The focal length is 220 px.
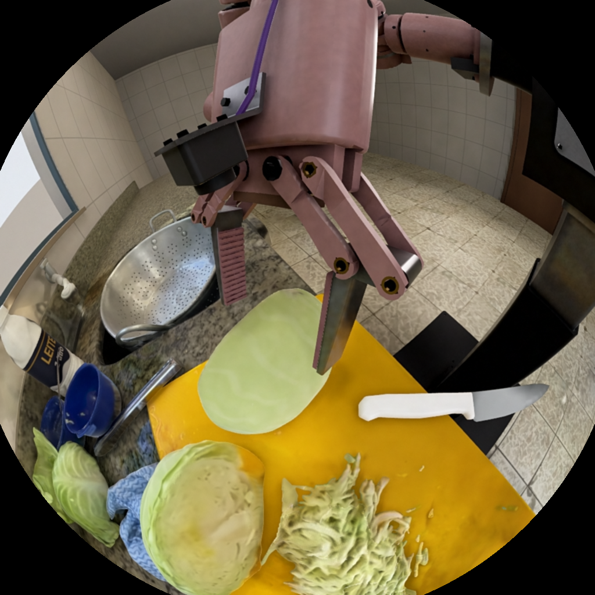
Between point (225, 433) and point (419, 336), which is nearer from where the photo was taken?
point (225, 433)

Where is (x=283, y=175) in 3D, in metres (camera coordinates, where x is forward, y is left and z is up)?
(0.076, 0.005, 0.046)

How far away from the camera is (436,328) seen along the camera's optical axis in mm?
820

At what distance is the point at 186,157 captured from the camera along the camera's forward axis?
2.12 inches

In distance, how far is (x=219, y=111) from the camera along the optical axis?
0.252 feet

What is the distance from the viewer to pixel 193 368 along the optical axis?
0.829ft

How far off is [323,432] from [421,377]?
0.704 m

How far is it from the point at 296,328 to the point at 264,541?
208mm

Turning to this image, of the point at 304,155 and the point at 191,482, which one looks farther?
the point at 191,482

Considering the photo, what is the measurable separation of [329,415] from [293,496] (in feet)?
0.286

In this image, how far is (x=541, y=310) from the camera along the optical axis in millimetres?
205

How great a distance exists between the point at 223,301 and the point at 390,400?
0.543ft

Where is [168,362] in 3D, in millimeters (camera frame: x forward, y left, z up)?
(247, 168, -84)

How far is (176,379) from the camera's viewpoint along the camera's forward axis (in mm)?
245

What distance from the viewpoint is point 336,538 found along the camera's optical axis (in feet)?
0.303

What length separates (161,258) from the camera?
62.1 cm

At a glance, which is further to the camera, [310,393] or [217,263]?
[310,393]

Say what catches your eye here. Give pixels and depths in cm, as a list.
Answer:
- white tap [73,296]: 26.4 cm
- kitchen knife [481,411]: 14.7 cm
- long metal utensil [124,419]: 19.7 cm
- pale green cabbage wedge [217,533]: 8.8 cm
- blue bowl [90,387]: 23.1 cm
